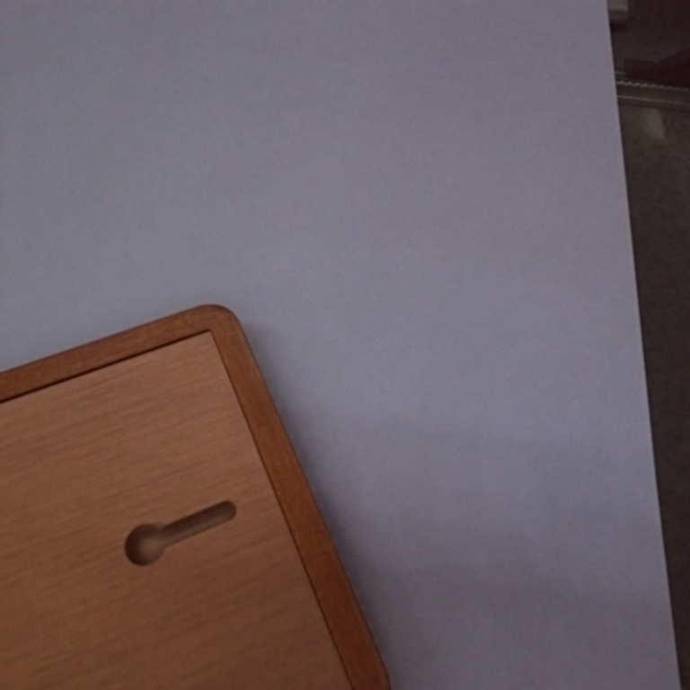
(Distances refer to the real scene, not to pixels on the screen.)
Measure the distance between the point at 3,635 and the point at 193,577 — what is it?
0.04 metres

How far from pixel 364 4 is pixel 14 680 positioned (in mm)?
296

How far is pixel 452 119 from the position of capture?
0.27m

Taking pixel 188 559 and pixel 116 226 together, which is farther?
pixel 116 226

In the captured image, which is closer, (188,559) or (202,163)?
(188,559)

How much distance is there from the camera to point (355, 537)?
188 mm

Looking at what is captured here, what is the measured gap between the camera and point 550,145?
0.27 meters

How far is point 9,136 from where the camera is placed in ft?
0.86

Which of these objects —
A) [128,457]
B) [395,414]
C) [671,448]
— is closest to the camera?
[128,457]

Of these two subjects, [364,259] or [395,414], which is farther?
[364,259]

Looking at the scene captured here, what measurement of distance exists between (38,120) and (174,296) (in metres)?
0.11

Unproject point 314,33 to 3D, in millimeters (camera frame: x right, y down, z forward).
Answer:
(-14, -140, 299)

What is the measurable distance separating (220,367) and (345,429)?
43 mm

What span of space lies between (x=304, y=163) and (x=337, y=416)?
0.11 m

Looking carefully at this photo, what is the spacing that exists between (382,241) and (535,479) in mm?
99

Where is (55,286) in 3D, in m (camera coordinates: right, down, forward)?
(-0.099, -0.020, 0.228)

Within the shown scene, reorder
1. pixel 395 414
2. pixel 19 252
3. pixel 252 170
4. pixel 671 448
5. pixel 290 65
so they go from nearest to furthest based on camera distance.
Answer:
pixel 395 414 < pixel 19 252 < pixel 252 170 < pixel 290 65 < pixel 671 448

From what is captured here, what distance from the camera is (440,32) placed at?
30.1cm

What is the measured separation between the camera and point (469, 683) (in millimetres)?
170

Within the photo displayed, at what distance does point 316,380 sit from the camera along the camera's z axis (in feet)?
0.70

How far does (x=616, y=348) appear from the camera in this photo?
0.725ft

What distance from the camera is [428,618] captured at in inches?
7.00

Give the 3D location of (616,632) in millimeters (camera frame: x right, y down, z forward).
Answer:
(72, 76, 177)
